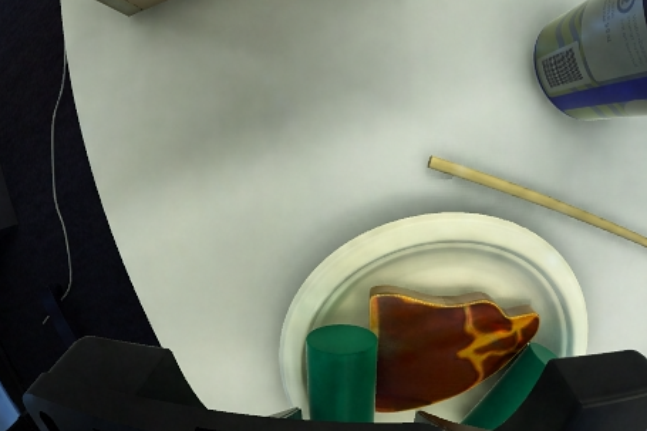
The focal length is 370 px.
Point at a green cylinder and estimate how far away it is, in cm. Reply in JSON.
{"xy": [332, 377], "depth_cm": 13.6}
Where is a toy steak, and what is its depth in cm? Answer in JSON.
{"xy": [430, 370], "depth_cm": 16.3}
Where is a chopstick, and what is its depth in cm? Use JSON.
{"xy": [583, 216], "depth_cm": 15.5}
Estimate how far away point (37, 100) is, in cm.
82.2
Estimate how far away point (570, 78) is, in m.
0.117
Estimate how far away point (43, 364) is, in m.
1.050
